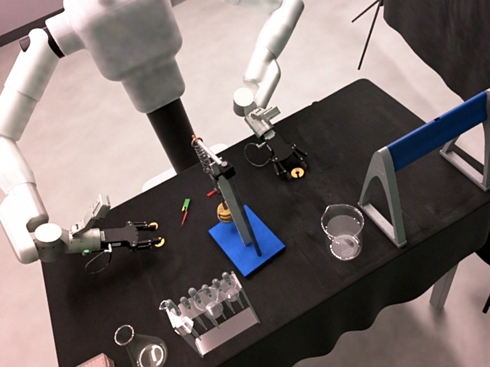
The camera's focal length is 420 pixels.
The large glass beaker at column 340, row 221 — how wide is it in reality?
Answer:
approximately 84 millimeters
what depth is the retort stand at column 238, row 240 at
Answer:
approximately 1093 millimeters
Camera distance of the spring?
Answer:
approximately 909 millimeters
